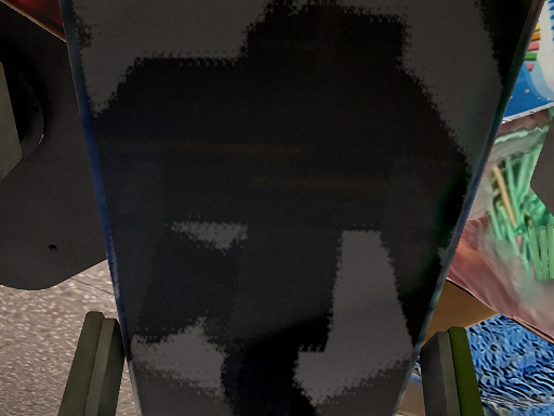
From the fingertips, the distance to the green stick near x=536, y=249 comes to 34.2 cm.
The sideways correction needed to align the end effector with point x=304, y=402 is 0.7 cm to the right.
Measured left/right from the fingertips, point x=300, y=363 sits 0.5 cm to the right.
